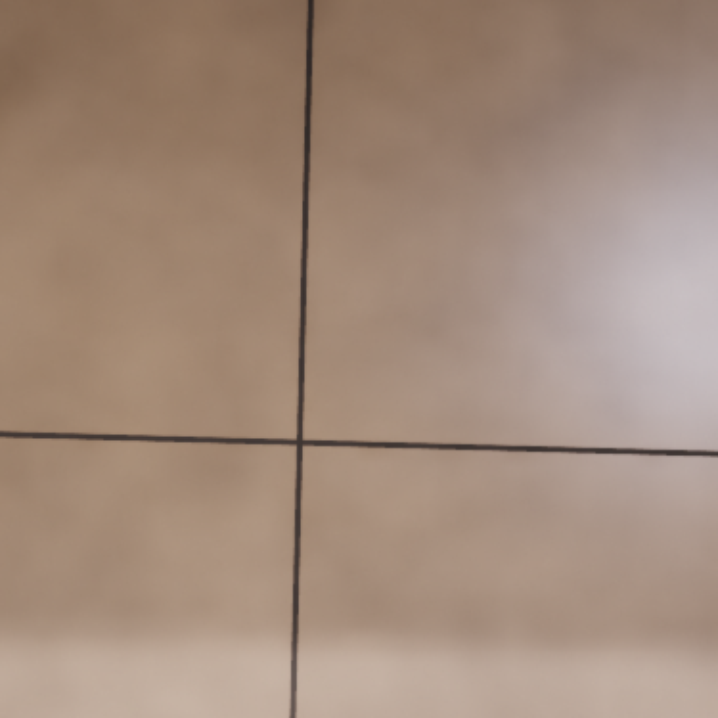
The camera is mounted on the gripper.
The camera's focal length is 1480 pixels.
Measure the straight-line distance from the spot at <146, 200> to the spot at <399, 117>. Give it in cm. 18.1
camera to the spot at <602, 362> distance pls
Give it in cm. 101.3
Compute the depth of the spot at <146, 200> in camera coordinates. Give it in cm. 101.0
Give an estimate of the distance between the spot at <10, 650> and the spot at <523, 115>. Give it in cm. 50.0
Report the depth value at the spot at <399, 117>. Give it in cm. 102.8
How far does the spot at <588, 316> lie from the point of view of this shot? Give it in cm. 101.7
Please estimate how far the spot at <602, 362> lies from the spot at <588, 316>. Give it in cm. 3.3
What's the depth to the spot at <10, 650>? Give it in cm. 96.3
